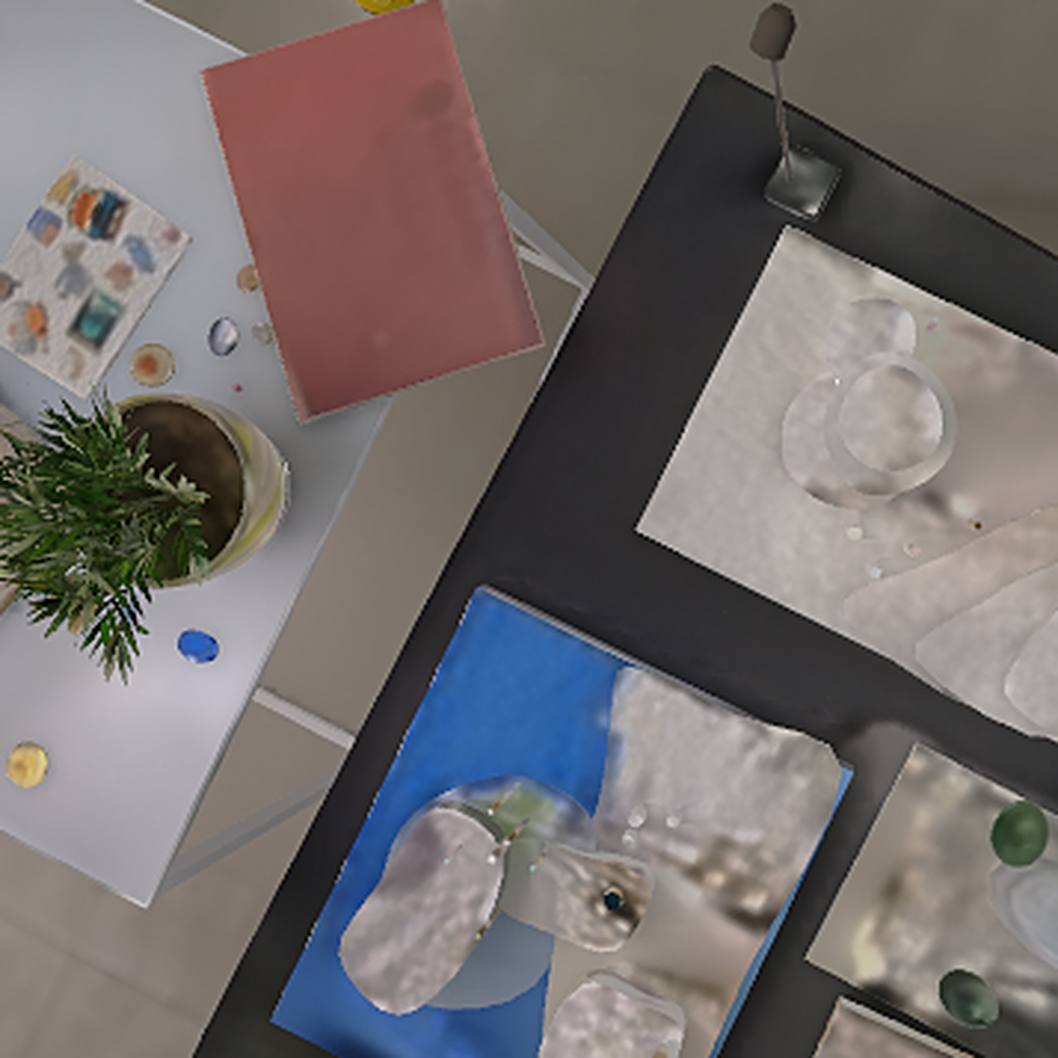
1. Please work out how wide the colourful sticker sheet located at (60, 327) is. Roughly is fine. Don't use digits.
Sixteen centimetres
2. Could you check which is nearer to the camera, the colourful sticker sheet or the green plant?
The green plant
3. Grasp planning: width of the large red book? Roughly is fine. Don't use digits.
Twenty-six centimetres
